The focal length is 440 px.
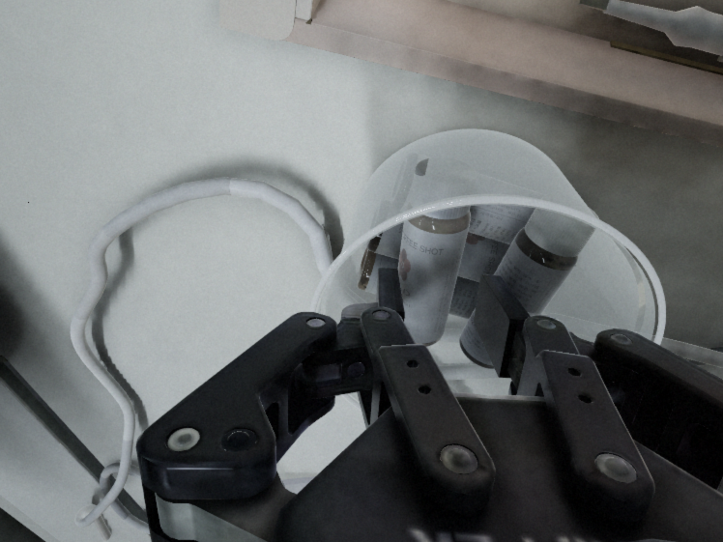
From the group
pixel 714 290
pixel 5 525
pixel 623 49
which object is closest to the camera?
pixel 623 49

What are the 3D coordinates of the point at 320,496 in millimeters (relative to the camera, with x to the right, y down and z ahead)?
(-7, 36, 71)

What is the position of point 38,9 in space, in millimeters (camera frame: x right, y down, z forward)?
(-121, -98, 165)

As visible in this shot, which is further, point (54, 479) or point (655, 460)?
point (54, 479)

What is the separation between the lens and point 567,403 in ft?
0.282

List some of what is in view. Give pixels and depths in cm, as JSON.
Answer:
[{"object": "grey cable", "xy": [130, 521], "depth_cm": 42.5}]

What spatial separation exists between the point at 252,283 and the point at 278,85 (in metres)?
0.107

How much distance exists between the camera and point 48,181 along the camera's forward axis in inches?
8.33

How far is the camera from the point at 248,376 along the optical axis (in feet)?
0.312

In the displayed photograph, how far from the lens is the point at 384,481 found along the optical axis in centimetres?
7.4

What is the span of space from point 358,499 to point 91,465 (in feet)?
1.437

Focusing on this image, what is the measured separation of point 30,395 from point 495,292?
1.222ft

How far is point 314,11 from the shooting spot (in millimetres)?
136

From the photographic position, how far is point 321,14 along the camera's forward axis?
137 millimetres

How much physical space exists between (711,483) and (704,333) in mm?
167

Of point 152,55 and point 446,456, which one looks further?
point 152,55

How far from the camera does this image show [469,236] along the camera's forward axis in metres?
0.185

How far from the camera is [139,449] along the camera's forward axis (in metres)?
0.076
